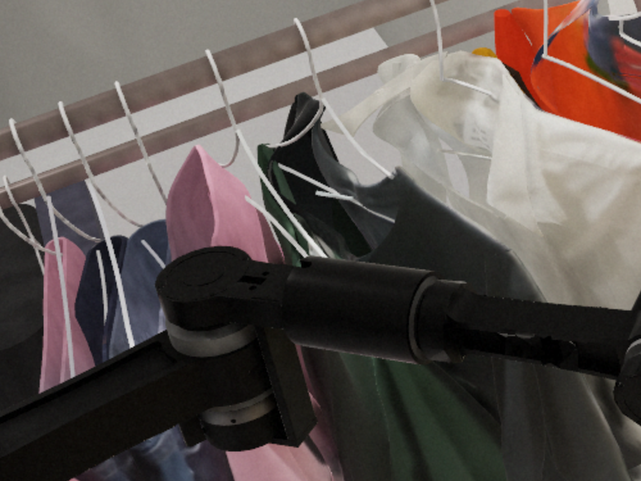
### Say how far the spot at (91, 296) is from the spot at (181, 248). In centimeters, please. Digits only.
11

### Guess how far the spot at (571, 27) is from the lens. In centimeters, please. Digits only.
160

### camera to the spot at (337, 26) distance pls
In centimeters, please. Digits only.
136

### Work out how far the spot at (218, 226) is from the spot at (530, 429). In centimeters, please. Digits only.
35

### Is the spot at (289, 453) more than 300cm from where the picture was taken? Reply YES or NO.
NO

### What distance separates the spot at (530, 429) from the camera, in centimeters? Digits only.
134

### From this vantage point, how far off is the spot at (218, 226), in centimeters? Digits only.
144

